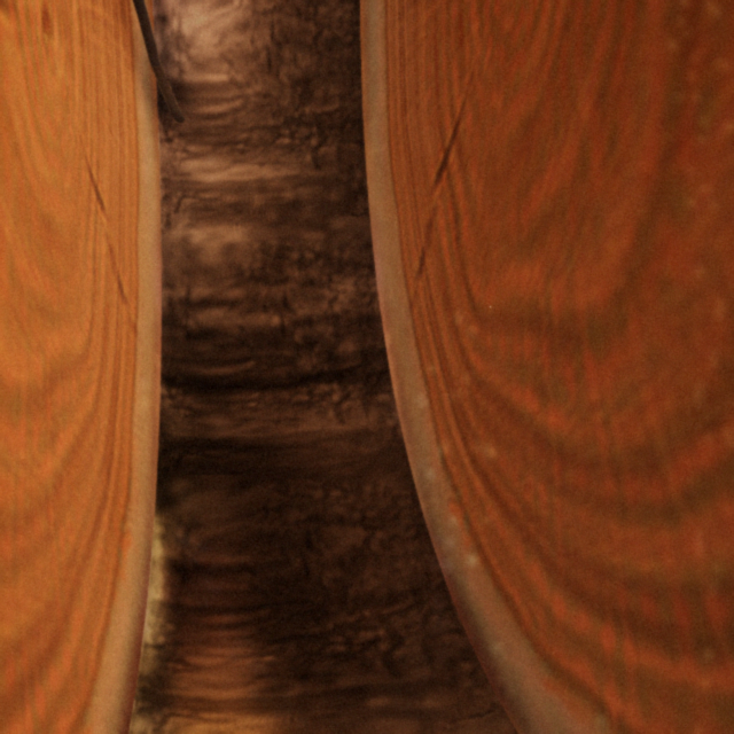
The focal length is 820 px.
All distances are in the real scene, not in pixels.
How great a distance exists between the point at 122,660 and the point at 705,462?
0.139 meters

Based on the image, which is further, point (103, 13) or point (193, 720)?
point (103, 13)

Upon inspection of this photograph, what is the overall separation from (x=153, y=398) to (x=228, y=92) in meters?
0.127

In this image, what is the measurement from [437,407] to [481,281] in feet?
0.181

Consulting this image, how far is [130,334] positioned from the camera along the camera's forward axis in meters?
0.260

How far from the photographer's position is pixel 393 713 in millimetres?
179

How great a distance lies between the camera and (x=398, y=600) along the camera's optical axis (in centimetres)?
21.4

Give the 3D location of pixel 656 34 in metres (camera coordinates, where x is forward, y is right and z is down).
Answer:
(0.114, 0.040, -0.046)

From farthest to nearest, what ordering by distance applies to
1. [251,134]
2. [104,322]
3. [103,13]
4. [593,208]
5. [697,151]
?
1. [251,134]
2. [103,13]
3. [104,322]
4. [593,208]
5. [697,151]

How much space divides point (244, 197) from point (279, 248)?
0.025m

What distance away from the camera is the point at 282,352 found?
290mm

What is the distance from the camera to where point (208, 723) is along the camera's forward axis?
180 mm

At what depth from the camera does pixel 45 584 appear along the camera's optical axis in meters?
0.143

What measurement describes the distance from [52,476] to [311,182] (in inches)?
7.38

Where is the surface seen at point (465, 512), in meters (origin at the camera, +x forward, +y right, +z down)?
(0.214, 0.026, 0.038)

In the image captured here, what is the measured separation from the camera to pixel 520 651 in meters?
0.172

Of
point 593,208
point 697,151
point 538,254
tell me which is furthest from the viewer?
point 538,254

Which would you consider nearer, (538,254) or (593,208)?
(593,208)

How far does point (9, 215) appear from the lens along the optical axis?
5.34 inches

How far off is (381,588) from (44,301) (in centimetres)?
11.6

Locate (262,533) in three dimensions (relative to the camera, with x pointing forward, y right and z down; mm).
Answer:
(241, -31, 49)

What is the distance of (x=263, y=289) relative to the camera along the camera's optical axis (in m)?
0.302

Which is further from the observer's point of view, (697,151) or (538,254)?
(538,254)
